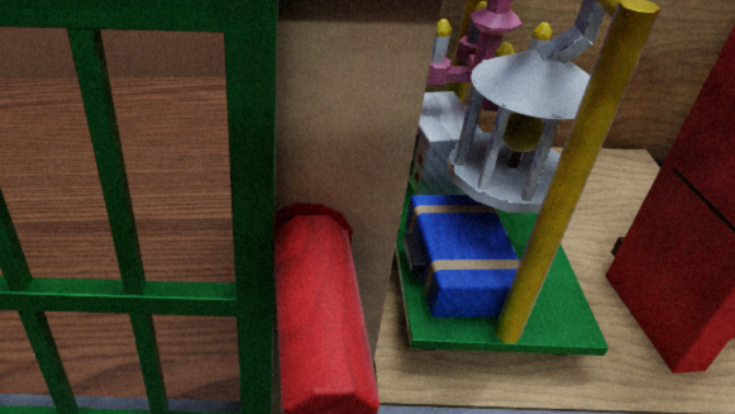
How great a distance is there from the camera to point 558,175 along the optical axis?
0.498ft

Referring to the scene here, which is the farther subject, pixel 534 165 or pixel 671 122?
pixel 671 122

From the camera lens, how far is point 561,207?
155mm

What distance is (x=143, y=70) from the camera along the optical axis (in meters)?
0.42

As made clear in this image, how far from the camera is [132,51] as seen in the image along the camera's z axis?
41.3 cm

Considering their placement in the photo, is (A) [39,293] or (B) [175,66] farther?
(B) [175,66]

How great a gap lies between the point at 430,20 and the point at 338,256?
44mm

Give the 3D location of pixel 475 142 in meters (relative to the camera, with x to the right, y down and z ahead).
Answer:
(0.033, -0.021, 0.201)

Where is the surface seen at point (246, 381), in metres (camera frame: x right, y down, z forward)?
(-0.030, 0.043, 0.147)

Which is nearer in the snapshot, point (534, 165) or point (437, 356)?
point (534, 165)

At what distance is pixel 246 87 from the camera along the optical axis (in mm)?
96

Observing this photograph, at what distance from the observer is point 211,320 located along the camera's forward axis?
0.873 ft

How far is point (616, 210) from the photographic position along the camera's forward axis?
271 millimetres

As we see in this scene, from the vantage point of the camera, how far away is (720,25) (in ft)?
0.91

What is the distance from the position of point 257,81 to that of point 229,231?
8.91 inches

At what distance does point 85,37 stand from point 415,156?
15.8 centimetres
